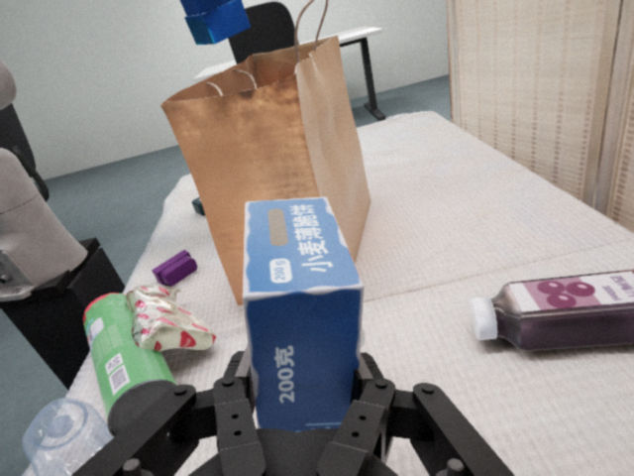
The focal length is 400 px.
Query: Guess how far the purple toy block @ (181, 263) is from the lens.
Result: 641 mm
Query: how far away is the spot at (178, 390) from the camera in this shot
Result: 161 mm
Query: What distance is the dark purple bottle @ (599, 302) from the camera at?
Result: 359 mm
